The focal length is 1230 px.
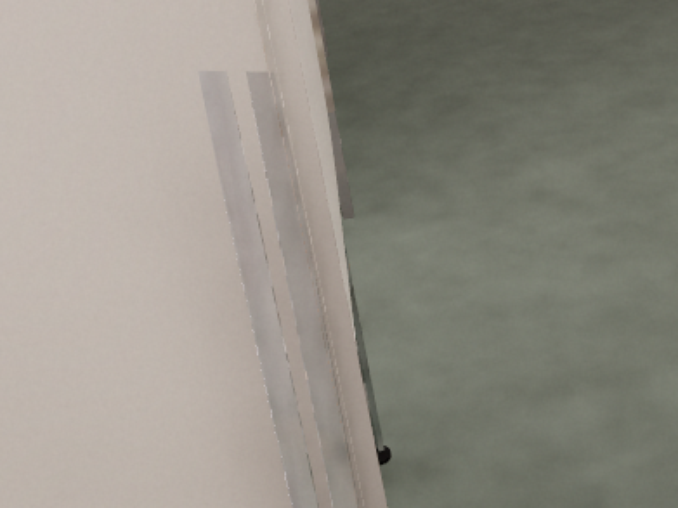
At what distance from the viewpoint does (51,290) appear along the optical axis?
694mm

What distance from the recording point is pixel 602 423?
7.489ft

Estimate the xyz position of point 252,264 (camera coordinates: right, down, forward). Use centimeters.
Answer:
(-4.8, 0.6, 69.2)

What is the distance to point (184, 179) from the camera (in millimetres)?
665

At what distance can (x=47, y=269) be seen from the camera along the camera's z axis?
0.687 m

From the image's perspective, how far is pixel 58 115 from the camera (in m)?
0.644

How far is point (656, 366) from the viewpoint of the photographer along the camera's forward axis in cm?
240.6

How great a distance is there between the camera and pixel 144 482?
2.504 ft

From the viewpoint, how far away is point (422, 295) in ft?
9.139

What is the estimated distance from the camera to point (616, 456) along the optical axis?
219.6 cm
